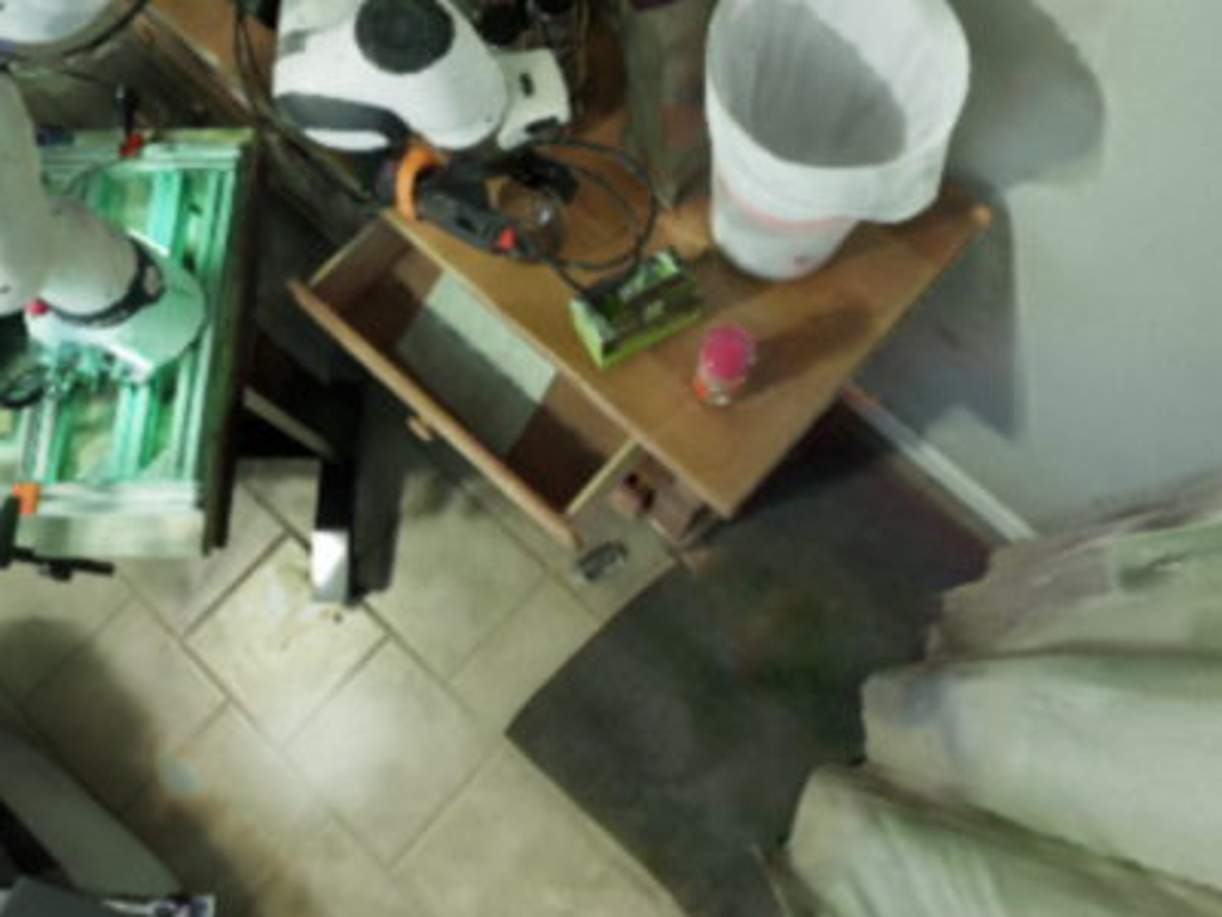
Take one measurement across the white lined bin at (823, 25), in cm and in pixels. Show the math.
True span ≈ 22.0 cm
Edge pixels: (706, 111), (958, 111)
Span in the image = 958 - 706 = 252 px
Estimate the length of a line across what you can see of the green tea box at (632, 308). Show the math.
True span ≈ 14.3 cm
Edge pixels: (582, 336), (693, 276)
Span in the image = √((693 - 582)² + (336 - 276)²) = 126 px
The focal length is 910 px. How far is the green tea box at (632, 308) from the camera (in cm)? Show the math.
Depth = focal length × true span / span in the image = 910 × 14.3 / 126 = 103.3 cm
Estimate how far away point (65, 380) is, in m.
1.09
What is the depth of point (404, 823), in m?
1.76
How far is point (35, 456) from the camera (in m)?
1.15
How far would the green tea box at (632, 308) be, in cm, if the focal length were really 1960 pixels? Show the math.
Depth = focal length × true span / span in the image = 1960 × 14.3 / 126 = 222.4 cm
